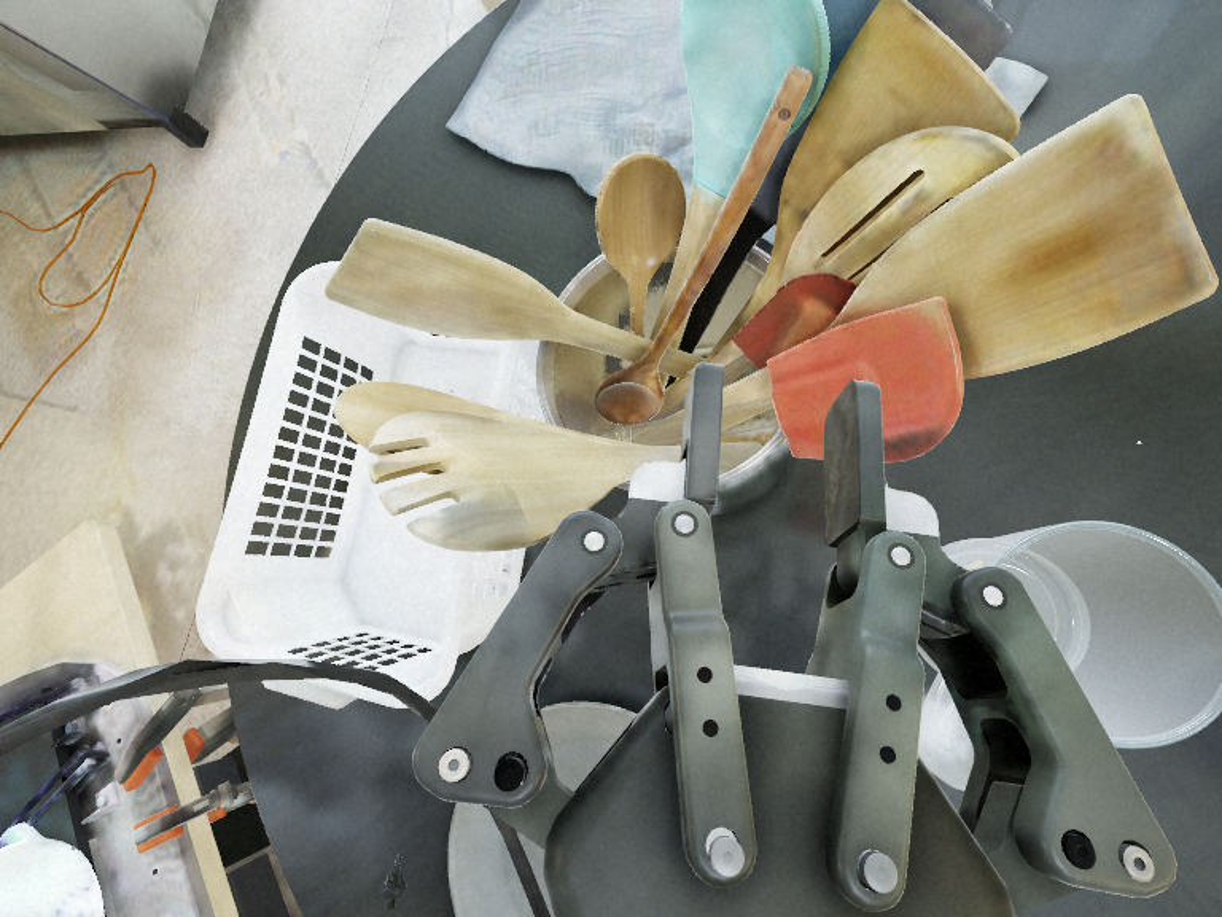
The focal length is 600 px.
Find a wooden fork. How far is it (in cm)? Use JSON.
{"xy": [500, 467], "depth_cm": 21.8}
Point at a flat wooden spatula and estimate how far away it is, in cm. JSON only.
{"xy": [1117, 249], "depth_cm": 15.6}
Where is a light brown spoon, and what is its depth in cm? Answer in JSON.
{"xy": [653, 212], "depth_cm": 30.3}
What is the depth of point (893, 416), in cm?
21.5
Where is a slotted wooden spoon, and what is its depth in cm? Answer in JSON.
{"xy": [963, 155], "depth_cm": 18.2}
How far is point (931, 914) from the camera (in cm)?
10.2
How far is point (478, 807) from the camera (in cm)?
42.3
